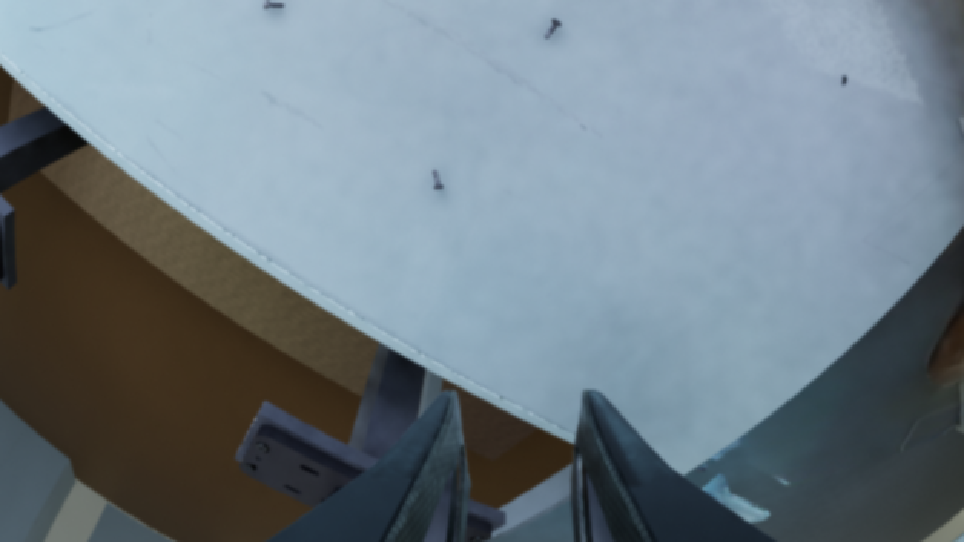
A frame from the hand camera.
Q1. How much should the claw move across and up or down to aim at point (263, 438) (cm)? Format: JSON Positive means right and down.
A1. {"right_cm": -16.5, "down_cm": 14.3}

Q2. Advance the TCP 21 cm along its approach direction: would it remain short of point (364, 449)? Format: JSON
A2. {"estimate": false}

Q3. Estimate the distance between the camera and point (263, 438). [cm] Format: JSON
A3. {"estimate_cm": 25.7}

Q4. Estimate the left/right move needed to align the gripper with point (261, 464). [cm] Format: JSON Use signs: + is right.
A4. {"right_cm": -18.1}

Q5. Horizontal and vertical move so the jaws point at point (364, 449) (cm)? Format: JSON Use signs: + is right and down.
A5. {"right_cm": -11.4, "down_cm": 19.4}

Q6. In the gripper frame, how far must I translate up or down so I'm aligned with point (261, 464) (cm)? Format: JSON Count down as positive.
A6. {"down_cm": 17.6}

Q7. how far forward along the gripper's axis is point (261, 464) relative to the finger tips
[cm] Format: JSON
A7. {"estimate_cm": 10.7}

